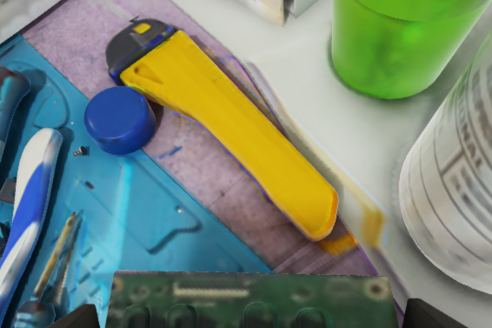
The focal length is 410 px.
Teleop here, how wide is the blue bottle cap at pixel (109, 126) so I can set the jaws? 1.2 in.
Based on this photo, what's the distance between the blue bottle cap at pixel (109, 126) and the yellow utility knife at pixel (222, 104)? 2.0 in.
